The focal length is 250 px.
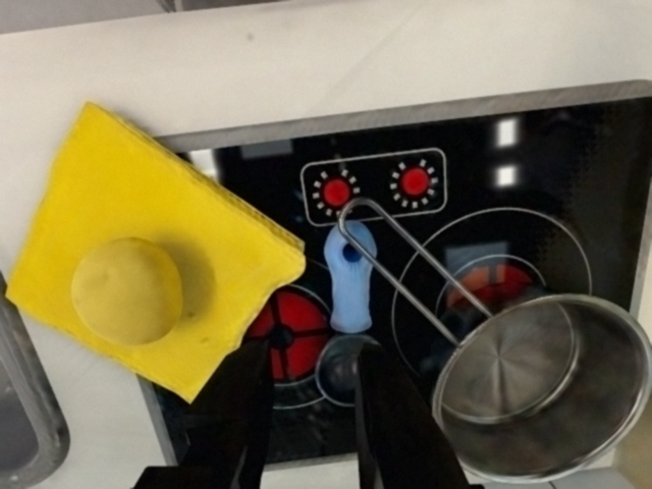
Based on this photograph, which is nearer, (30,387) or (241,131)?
(241,131)

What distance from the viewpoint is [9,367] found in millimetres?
131

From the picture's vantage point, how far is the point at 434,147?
116 mm

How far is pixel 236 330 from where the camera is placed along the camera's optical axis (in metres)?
0.12

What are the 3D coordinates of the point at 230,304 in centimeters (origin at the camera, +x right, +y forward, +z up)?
(-4.6, 12.0, -2.8)

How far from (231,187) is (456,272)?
119mm

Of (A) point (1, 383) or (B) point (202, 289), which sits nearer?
(B) point (202, 289)

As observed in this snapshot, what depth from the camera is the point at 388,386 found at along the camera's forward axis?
6.4cm

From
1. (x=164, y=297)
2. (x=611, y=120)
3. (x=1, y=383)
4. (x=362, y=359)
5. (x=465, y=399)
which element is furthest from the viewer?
(x=1, y=383)

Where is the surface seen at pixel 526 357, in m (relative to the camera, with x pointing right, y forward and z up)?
(0.112, 0.140, -0.063)

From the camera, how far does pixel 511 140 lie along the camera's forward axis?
11.6 cm

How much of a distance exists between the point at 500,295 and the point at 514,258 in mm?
26

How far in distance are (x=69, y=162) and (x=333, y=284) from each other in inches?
4.82

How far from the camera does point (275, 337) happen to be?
134 mm

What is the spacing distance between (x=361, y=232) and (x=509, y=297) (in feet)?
0.24

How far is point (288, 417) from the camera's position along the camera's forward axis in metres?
0.15

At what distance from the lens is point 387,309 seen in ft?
0.44
